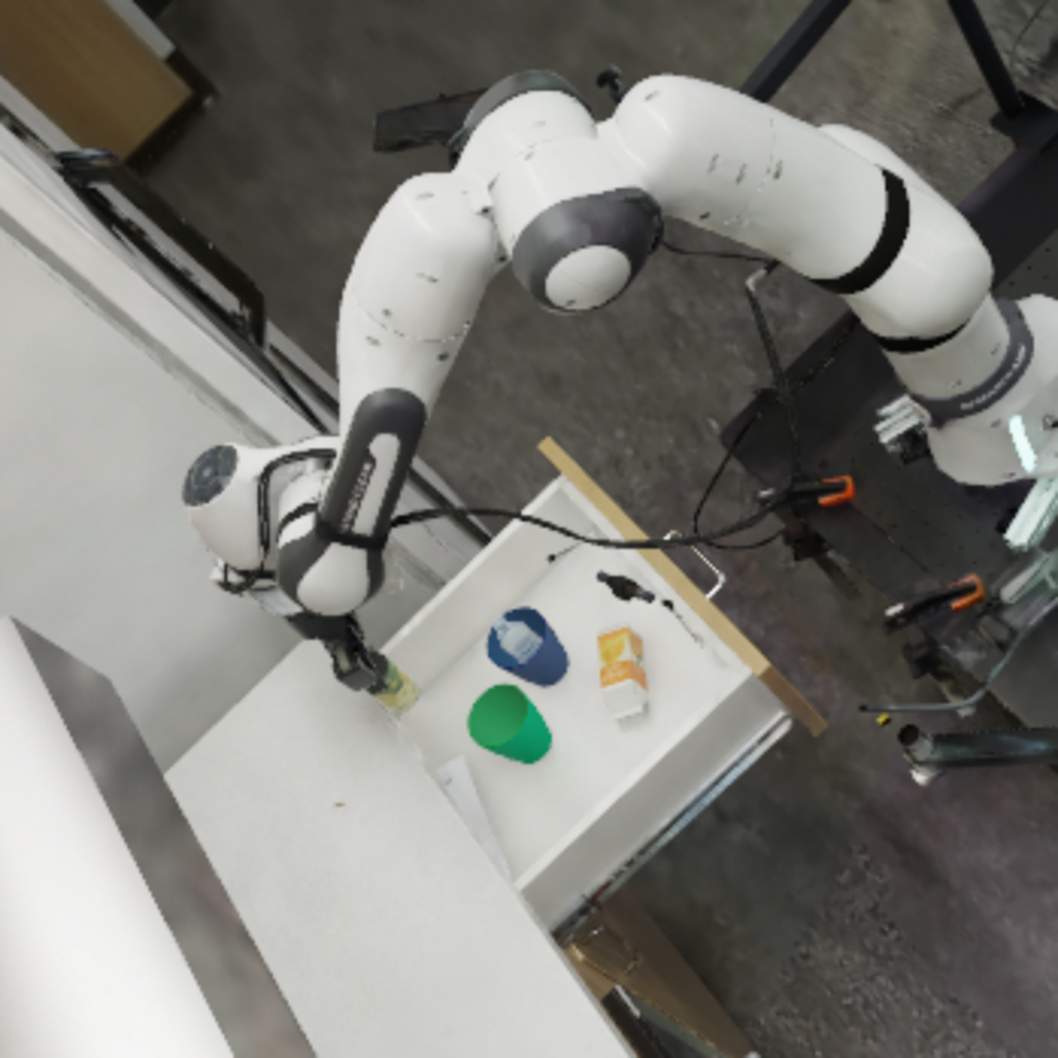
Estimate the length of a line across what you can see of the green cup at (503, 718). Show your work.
Actual size ≈ 9.8 cm
Endpoints: (473, 703), (551, 742)
Size in the image = √((551 - 473)² + (742 - 703)²) = 87 px
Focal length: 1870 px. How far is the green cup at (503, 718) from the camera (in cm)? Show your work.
Depth = focal length · actual size / size in the image = 1870 · 9.8 / 87 = 210.6 cm
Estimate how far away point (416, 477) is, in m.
2.678
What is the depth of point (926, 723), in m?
2.703
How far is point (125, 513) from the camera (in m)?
2.034
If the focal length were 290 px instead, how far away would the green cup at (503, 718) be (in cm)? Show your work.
Depth = focal length · actual size / size in the image = 290 · 9.8 / 87 = 32.7 cm
